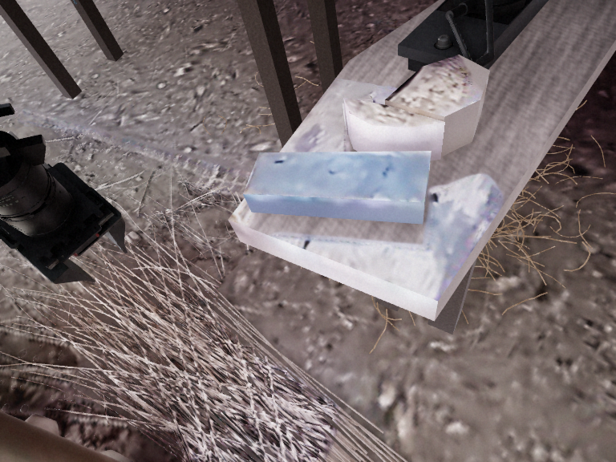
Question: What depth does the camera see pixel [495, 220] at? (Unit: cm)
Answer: Estimated at 29.6 centimeters.

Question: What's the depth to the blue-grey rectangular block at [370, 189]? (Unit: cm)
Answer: Looks like 28.8 centimeters.

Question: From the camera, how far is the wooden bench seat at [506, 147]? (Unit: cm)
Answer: Approximately 32.3 centimeters.

